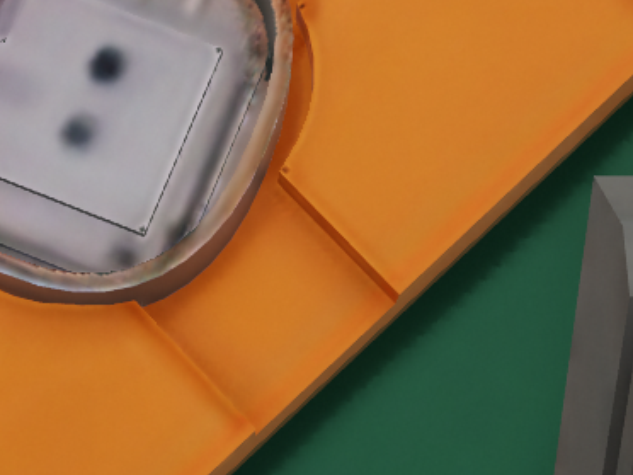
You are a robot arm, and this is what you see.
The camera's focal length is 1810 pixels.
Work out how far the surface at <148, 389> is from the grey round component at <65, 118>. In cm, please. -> 1.9 cm
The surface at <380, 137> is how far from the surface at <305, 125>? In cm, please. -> 0.5 cm
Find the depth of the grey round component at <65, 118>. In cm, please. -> 12.2 cm
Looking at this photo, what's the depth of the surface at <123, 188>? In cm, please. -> 12.1 cm
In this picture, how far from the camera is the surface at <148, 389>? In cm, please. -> 11.8 cm
